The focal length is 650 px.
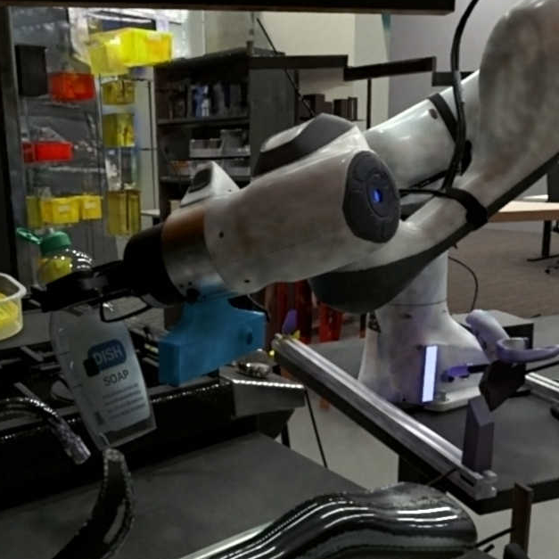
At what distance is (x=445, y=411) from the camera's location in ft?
3.054

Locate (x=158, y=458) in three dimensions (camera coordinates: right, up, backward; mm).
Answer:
(-150, -222, -782)

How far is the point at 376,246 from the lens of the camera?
47.6 cm

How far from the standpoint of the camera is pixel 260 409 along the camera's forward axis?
87.9cm

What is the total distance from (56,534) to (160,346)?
0.257 meters

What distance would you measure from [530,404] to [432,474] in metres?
0.257

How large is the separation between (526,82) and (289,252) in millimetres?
260

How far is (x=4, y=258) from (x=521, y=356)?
1752 millimetres

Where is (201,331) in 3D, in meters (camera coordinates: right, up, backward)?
(-0.066, -0.044, -0.543)

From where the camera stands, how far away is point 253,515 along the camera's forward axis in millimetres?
669

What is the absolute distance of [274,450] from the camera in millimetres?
822

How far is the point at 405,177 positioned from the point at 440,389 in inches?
12.31

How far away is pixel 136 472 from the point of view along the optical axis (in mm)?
756

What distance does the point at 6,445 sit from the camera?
2.151ft

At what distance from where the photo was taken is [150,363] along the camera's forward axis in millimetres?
839

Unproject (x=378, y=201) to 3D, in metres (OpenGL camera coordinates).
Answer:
(0.071, 0.057, -0.484)

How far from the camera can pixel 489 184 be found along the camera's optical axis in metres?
0.593

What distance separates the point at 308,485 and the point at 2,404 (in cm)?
47.0
